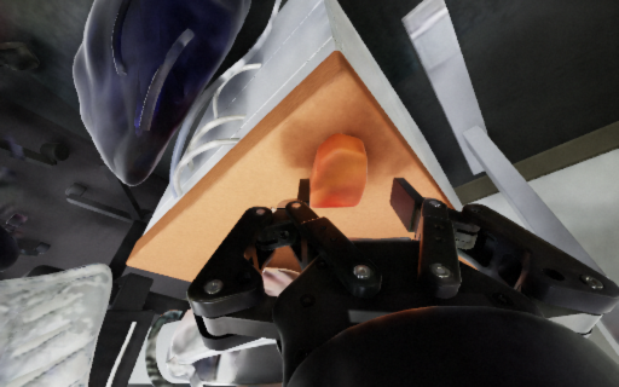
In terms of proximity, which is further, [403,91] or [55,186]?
[55,186]

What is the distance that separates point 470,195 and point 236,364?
105.3cm

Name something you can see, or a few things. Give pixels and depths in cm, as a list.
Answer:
- orange-red block (339,160): 15.6 cm

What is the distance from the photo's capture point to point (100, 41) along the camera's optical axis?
0.286 meters

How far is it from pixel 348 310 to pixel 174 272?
14.37 inches

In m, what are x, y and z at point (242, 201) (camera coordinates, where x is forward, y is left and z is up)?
(0.220, 0.064, -0.008)

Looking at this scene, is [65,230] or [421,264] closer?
[421,264]

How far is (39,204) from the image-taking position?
3.568ft

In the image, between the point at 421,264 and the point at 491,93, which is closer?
the point at 421,264

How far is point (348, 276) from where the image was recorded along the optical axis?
7.4 centimetres

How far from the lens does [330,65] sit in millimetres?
147

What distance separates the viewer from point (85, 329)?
47.5 centimetres

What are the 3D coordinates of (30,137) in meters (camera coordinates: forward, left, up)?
(0.799, 0.968, 0.195)

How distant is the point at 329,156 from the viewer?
6.04 inches

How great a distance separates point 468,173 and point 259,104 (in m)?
1.030

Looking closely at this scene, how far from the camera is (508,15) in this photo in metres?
0.558

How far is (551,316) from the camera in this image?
74 millimetres

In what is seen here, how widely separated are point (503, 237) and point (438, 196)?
12.9 centimetres
